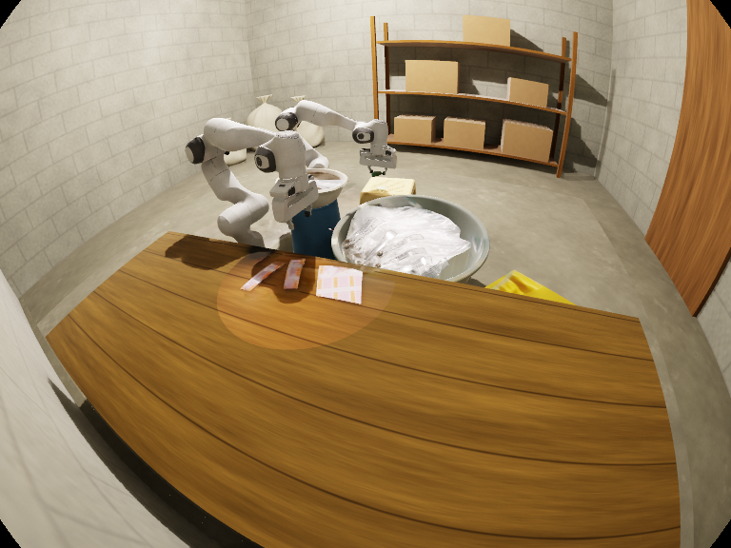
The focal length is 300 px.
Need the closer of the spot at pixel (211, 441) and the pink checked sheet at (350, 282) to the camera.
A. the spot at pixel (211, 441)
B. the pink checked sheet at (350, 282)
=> A
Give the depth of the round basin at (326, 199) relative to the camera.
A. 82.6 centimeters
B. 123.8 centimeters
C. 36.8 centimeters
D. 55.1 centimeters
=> B
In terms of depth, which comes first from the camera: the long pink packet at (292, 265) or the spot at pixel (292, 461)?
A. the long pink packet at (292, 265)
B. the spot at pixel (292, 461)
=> B
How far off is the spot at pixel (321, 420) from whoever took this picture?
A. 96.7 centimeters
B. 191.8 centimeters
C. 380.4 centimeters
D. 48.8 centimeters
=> D
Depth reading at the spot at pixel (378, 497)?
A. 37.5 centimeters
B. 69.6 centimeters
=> A
